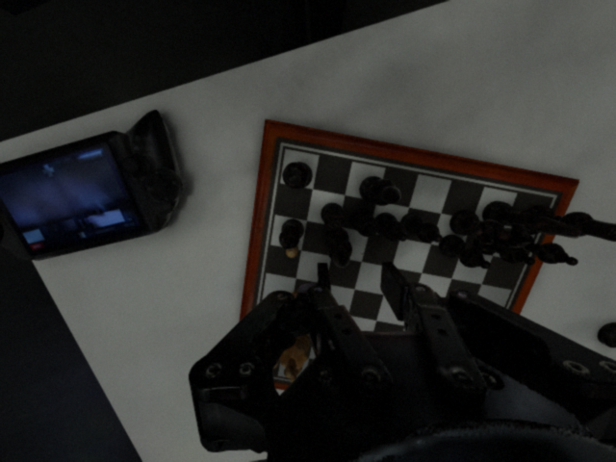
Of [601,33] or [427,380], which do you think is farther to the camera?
[601,33]

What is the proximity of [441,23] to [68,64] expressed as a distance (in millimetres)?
1378

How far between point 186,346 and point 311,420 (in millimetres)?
373

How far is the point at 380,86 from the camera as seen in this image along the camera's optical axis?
10.54 inches

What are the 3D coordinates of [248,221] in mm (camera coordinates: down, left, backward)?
(-12, 78, -310)

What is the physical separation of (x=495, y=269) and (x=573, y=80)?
0.227m

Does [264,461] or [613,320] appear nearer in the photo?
[613,320]

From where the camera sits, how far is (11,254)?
114.5cm

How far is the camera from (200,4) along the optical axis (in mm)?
879

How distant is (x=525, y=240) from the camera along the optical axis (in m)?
0.193

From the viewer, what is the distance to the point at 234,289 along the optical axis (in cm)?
33.3

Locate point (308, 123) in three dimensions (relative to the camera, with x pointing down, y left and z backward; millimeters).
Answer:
(-128, -1, -280)

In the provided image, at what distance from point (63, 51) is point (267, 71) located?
4.131 ft

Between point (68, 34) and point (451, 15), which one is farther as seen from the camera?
point (68, 34)

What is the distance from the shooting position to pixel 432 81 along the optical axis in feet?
0.869

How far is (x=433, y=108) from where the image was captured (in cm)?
27.1

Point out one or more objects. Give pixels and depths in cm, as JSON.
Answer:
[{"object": "black pawn", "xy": [552, 249], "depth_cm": 23.8}, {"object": "black handheld controller", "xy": [105, 203], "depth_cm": 27.1}]

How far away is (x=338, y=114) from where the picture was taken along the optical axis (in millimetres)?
276
